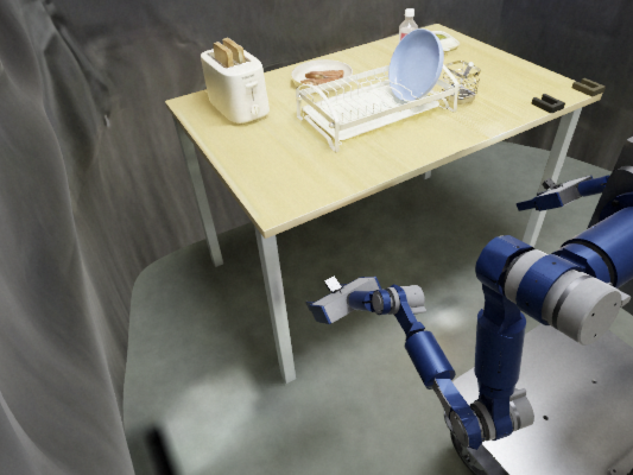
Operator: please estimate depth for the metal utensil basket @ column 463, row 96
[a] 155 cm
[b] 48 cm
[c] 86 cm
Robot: a
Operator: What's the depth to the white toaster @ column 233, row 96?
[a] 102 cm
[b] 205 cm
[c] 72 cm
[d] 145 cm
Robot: d
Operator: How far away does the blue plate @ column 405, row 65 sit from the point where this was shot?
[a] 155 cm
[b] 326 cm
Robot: a
